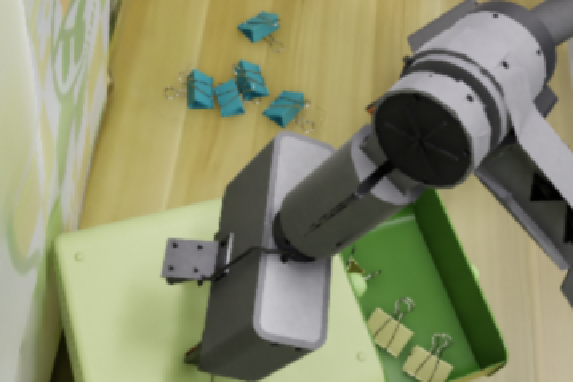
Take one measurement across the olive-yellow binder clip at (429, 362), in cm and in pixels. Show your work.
Actual size ≈ 5.5 cm
Endpoints: (419, 381), (446, 334)
Size in the image = sqrt((446 - 419)^2 + (381 - 334)^2) = 54 px
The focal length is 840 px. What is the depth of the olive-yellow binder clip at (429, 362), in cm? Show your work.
Distance from the camera = focal length * actual size / size in the image = 840 * 5.5 / 54 = 85.6 cm
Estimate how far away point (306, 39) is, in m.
1.073
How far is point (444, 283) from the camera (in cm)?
84.9
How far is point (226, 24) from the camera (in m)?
1.051
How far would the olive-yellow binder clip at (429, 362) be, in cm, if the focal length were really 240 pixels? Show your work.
Distance from the camera = focal length * actual size / size in the image = 240 * 5.5 / 54 = 24.4 cm
